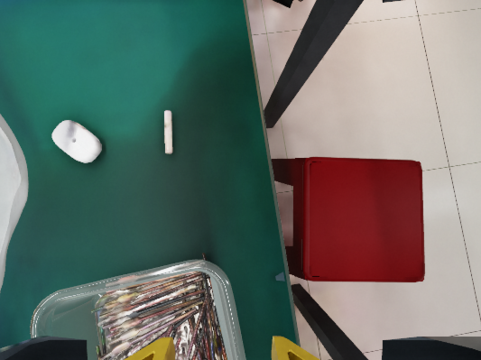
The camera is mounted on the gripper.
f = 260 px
Operator: How wide must the gripper open to fit around the white rounded block at column 67, row 134 in m? Answer in JSON.
Robot: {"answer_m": 0.022}
Operator: How far does the white rounded block at column 67, row 134 extend at its longest in m? Answer in JSON.
Robot: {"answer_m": 0.035}
Operator: please estimate depth for the thin white sleeve at column 169, row 136
In m, please. Answer in JSON.
Robot: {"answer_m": 0.199}
